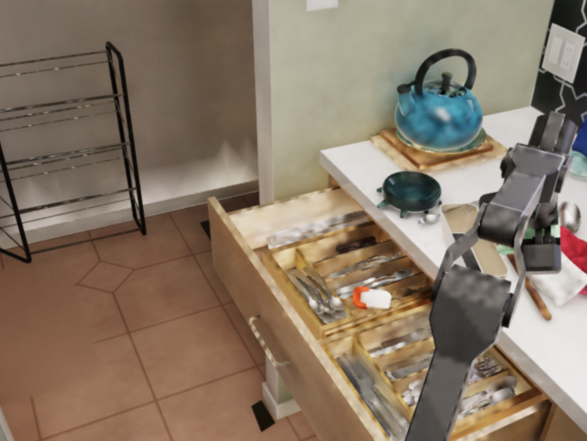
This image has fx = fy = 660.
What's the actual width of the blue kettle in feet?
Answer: Close to 0.6 feet.
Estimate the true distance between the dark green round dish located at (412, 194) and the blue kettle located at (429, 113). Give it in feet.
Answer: Around 0.7 feet.
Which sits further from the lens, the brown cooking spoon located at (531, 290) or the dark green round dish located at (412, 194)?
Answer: The dark green round dish sits farther back.
